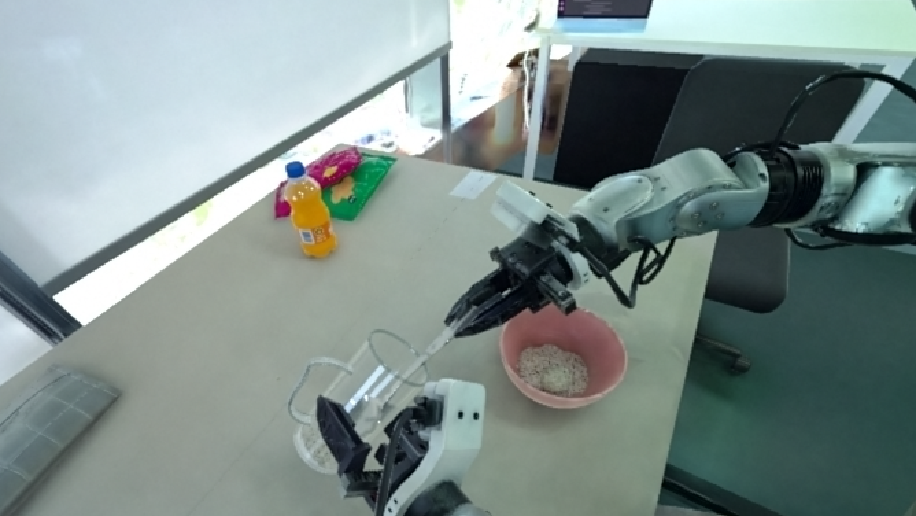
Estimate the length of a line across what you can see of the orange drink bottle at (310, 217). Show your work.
Physical size ≈ 13.7 cm
Edge pixels: (297, 178), (324, 256)
Apparent size = sqrt((324 - 297)^2 + (256 - 178)^2) = 83 px
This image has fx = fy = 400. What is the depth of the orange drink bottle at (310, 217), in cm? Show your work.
Depth = focal length * physical size / apparent size = 400 * 13.7 / 83 = 66.0 cm
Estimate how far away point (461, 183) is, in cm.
79.6
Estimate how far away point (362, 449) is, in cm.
28.3
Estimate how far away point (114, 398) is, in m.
0.526
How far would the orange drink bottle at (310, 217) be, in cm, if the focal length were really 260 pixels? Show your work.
Depth = focal length * physical size / apparent size = 260 * 13.7 / 83 = 42.9 cm
